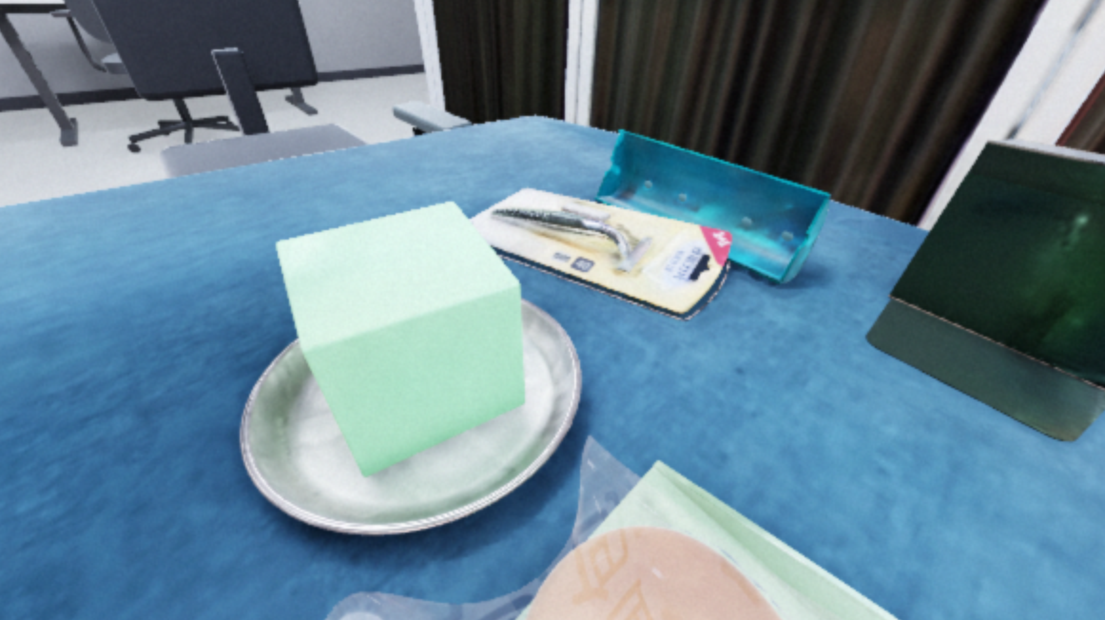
Let me know whether the green block exceeds 10 centimetres in width. Answer yes or no.
Answer:
No
Estimate the distance between the camera and the silver plate. (in centimeters) Number only.
Answer:
18
which is deeper the green block or the packaged razor
Answer:
packaged razor
